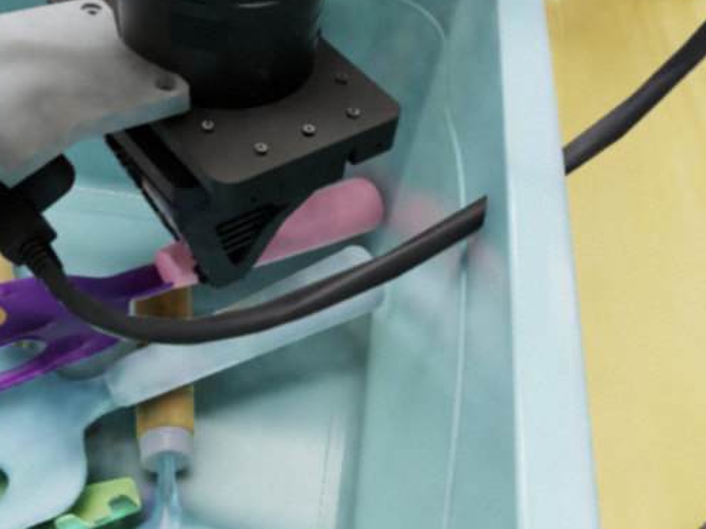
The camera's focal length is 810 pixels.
Now determine: pixel column 665, row 417 or the purple rake at pixel column 81, row 340, which is farther from the camera? Answer in a sentence.
Pixel column 665, row 417 is more distant.
Tell me how far into the scene pixel column 528, row 138 sits, measured from the camera. Answer in a sentence.
Pixel column 528, row 138 sits about 179 mm away.
From the viewpoint of this shot, is pixel column 80, row 186 under 300 mm away? Write 1 for yes and 0 for no.
0
How far from the camera would you say pixel column 560, row 489 is? Tell me briefly.
Looks like 127 mm.
Looking at this photo, would you say pixel column 456, row 415 is nearer to the camera than pixel column 90, row 273? Write 1 for yes and 0 for no.
1
In this picture, how far from the camera is pixel column 547, row 401? Tell me briefly.
Roughly 137 mm.
Any idea how far the purple rake at pixel column 81, row 340 is from pixel column 547, row 401? Answer in a sentence.
It comes to 167 mm.
Pixel column 80, row 186 from pixel column 665, row 417, distance? Tell me briefly.
About 284 mm, straight-line.
